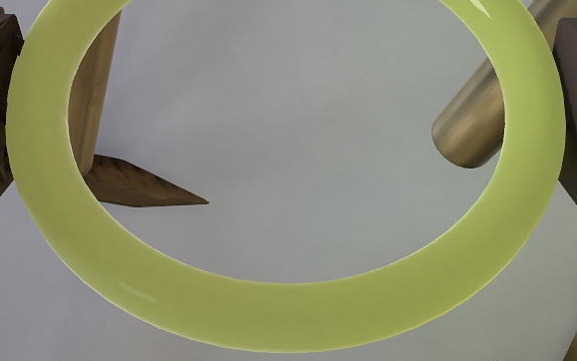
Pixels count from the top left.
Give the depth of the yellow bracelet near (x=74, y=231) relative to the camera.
Depth: 76mm.

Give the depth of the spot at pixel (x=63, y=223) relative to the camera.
Depth: 76mm.

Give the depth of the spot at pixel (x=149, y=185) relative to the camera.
Depth: 289mm.

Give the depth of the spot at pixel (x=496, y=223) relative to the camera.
Depth: 76mm.

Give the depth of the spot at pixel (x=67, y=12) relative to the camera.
Depth: 93mm.

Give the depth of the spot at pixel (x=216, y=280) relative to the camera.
Depth: 73mm.

